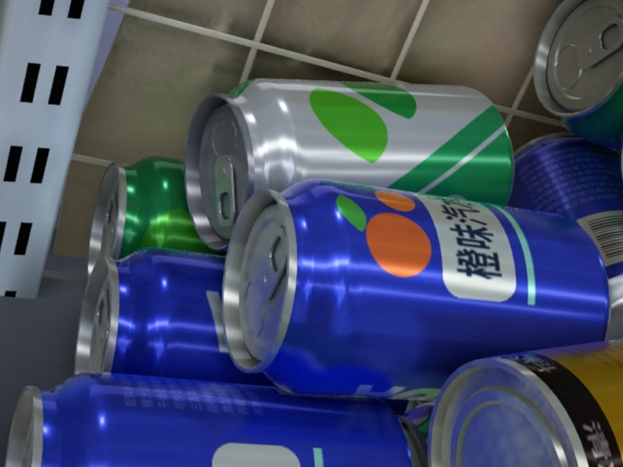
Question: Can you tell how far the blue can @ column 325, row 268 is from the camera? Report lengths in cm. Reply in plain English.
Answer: Depth: 26.7 centimeters.

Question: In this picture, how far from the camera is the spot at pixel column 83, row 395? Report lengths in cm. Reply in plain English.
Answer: Its depth is about 26.1 centimeters.

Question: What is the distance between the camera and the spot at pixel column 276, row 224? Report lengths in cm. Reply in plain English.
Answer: Somewhere near 28.9 centimeters.

